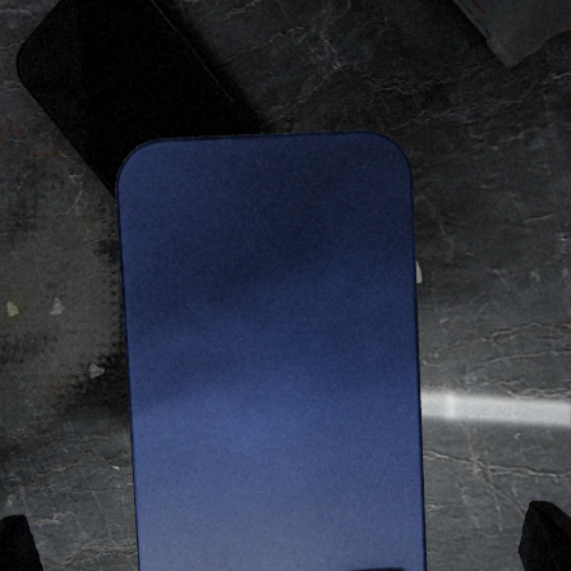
How far back from the lens is the phone seen at column 327, row 533? Measure in millimetres. Use a full sentence.
Answer: Relative to the camera, the phone seen at column 327, row 533 sits at a depth of 123 mm.
Say the depth of the surface at column 360, row 55. Measure in millimetres. Use a full sentence.
Answer: The distance between the lens and the surface at column 360, row 55 is 202 mm.
The black rounded rectangle seen at column 224, row 97: less than 100 mm from camera? True or false?
Answer: False
Relative to the surface at column 358, row 358, how far back does the surface at column 248, row 38 sit? Measure in millimetres. Use a full sentence.
Answer: The range offset of the surface at column 248, row 38 beyond the surface at column 358, row 358 is 91 mm.
i need the depth for the surface at column 179, row 14
Measure in millimetres. Use a full sentence.
Answer: In this image, the depth of the surface at column 179, row 14 is roughly 212 mm.
Distance of the surface at column 252, row 92 from the lens? Measure in millimetres. Use a full sentence.
Answer: From where the picture was taken, the surface at column 252, row 92 is about 215 mm away.
does the surface at column 183, row 63 sit further than 84 mm away from the lens
True or false?
Answer: True
In this picture, how far from the camera is the surface at column 254, row 423? Measure in millimetres. Use a full sentence.
Answer: The camera is separated from the surface at column 254, row 423 by 119 mm.
